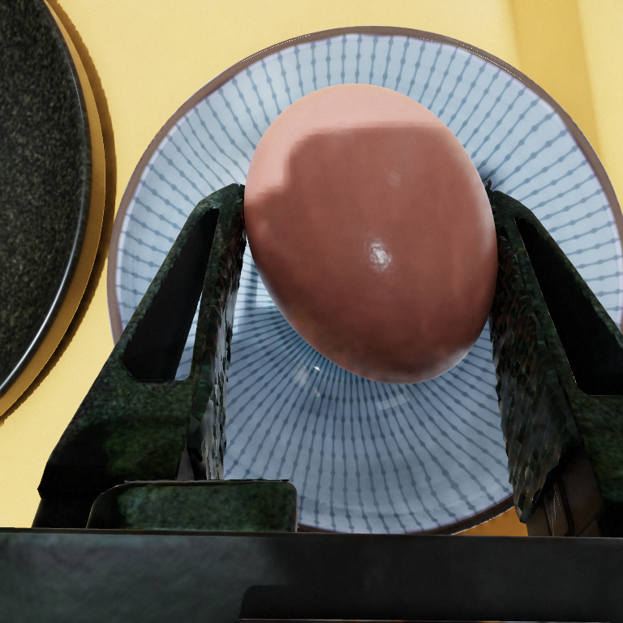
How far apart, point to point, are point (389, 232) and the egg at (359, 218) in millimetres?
5 millimetres

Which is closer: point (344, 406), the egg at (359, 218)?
the egg at (359, 218)

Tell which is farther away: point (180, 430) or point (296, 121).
point (296, 121)

